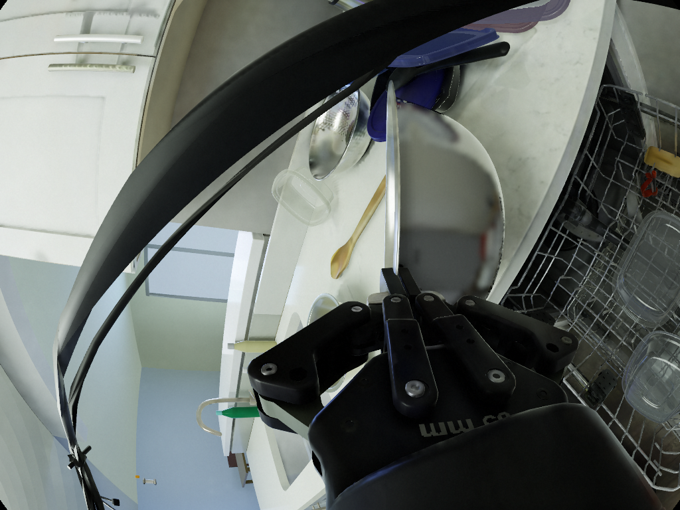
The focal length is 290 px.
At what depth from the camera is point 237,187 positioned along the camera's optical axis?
78.6 centimetres

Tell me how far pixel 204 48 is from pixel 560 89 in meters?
0.756

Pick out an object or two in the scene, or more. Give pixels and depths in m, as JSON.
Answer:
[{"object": "clear plastic container", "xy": [303, 200], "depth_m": 0.838}, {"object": "silver bowl", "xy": [465, 204], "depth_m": 0.172}]

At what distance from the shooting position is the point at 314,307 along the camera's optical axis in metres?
0.618

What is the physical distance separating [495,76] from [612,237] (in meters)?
0.422

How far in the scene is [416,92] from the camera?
41.7 cm

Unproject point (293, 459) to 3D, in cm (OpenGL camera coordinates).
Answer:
(-22.2, -96.7, -112.0)

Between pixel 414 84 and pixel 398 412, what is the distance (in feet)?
1.685

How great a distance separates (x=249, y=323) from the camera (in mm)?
1075

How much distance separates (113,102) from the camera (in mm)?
306

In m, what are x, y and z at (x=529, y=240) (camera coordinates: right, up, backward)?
(0.231, 0.018, -0.300)

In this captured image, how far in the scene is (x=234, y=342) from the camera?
3.495 ft

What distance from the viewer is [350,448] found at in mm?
60

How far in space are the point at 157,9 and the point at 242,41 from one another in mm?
365

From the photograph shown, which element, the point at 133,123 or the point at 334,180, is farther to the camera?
the point at 334,180

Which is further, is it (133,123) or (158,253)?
(133,123)

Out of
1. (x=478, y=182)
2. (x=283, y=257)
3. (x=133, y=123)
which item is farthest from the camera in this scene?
(x=283, y=257)

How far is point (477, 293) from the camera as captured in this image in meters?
0.196
